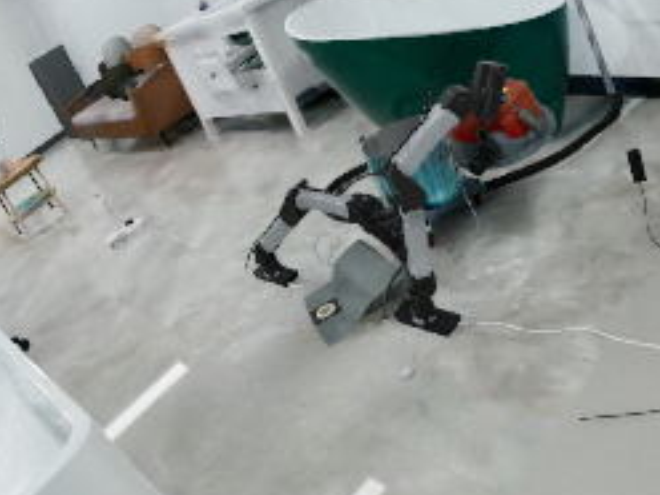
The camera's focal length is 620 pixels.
How far is the grey bent sheet at pixel (357, 264) from the white cabinet drawer at pixel (224, 65) (metres)? Answer: 1.67 m or so.
Could you estimate how far the white cabinet drawer at pixel (224, 65) is from the camera (metres)? Answer: 3.07 m from the camera.
How far from point (147, 328) is point (653, 472) (metres)? Answer: Roughly 1.82 m.
What distance separates the grey bent sheet at pixel (357, 264) from the camera (metres)? Answer: It's about 1.87 m away.
How far away does point (243, 171) sit from the point where this was shot (metres)? Answer: Roughly 3.25 m from the viewpoint.
Along the viewing direction, how far away is point (65, 379) (metres)? Answer: 2.22 m from the camera.
